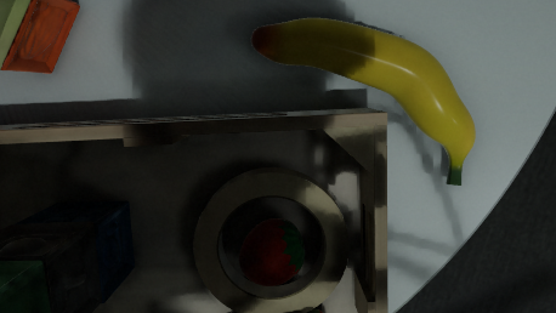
How far back is pixel (x=529, y=301) relative to the blue block located at (x=113, y=234), as seen by the camera, in cm? Just the number.
83.2

Estimate depth: the orange block located at (x=39, y=40). Report lengths in cm. Just the number.
26.0

Estimate how far from the lens the grey block located at (x=77, y=261) is. Report lengths in cm. Just the number.
23.6

farther from camera: pixel (x=390, y=235) than the small red fruit located at (x=265, y=249)? (Y/N)
Y

Is the yellow banana located at (x=387, y=74) located more distant from the camera compared to pixel (x=198, y=176)? (Y/N)
N

Estimate depth: pixel (x=362, y=74). Report lengths in cm. Just the number.
26.0

Q: distance between pixel (x=362, y=74) and the blue block located at (x=113, y=234), in cm? Just the number.
20.3

How much distance separates the camera from pixel (x=436, y=152), in cm? Just the number.
30.1

